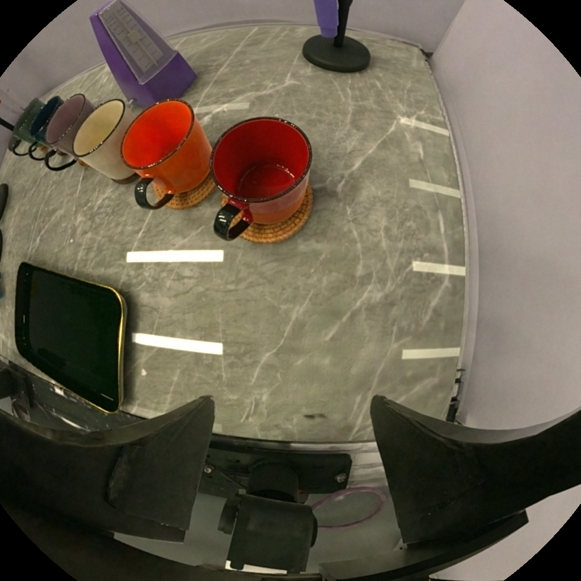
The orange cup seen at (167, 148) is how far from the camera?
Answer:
10.4 inches
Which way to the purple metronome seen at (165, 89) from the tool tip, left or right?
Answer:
Left
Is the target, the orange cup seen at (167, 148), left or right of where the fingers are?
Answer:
Left
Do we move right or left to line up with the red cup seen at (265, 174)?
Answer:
Left
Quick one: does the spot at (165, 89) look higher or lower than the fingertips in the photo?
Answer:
Higher
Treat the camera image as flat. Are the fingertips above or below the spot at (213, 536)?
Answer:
Above
